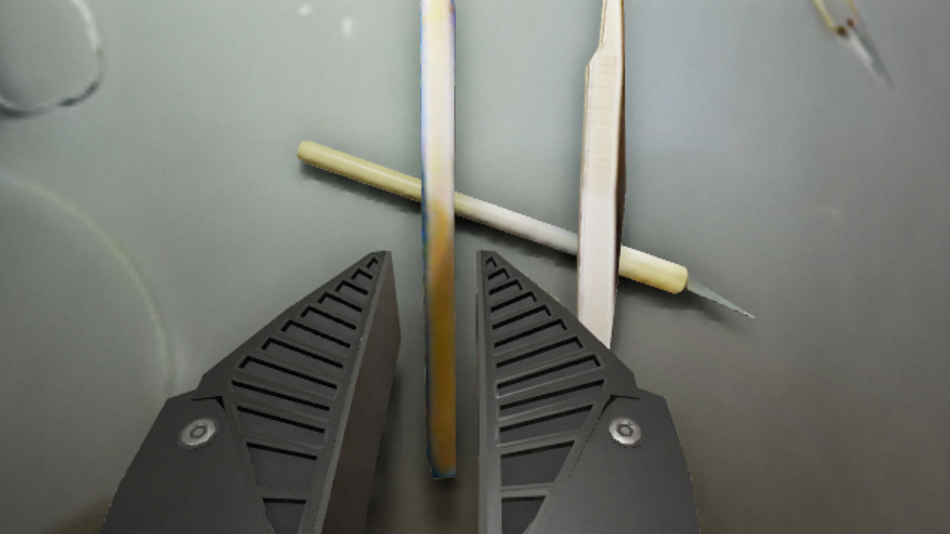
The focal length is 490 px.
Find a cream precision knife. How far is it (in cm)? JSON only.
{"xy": [325, 155], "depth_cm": 12.7}
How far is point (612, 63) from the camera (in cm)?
13.5
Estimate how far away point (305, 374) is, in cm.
8.2
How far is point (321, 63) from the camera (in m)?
0.134
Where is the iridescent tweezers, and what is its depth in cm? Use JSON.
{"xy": [443, 88], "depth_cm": 12.9}
